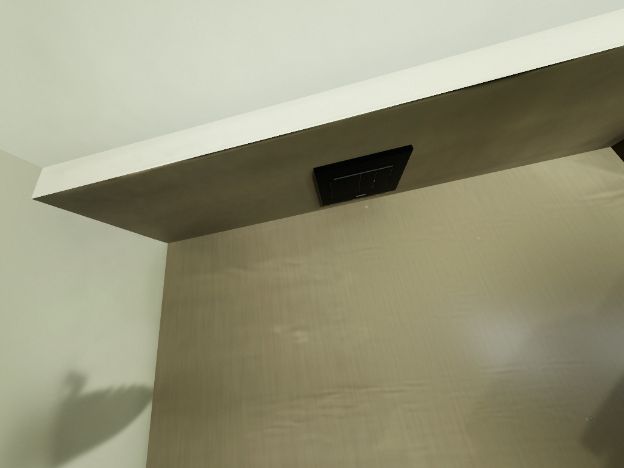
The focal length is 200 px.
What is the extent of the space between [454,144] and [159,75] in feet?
1.057

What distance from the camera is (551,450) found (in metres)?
0.224

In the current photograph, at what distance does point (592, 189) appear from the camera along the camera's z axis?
0.993ft

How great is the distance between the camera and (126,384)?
0.279m

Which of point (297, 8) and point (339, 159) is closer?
point (297, 8)

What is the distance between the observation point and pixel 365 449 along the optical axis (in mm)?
250

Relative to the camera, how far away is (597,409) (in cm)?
22.8

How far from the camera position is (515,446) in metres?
0.230

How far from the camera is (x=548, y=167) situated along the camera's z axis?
324 millimetres

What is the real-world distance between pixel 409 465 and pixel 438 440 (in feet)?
0.150

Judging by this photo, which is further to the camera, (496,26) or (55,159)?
(55,159)

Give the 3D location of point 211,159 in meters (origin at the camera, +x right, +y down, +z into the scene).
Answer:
(-0.108, -0.079, 0.213)

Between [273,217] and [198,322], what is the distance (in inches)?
8.56

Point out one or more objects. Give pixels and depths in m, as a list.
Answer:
- black wall panel [322, 180]: 0.265 m

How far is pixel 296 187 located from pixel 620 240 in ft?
1.493

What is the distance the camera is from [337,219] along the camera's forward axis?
0.354 metres

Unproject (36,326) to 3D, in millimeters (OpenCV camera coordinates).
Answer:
(-290, 98, 210)

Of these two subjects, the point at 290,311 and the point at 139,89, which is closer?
the point at 139,89
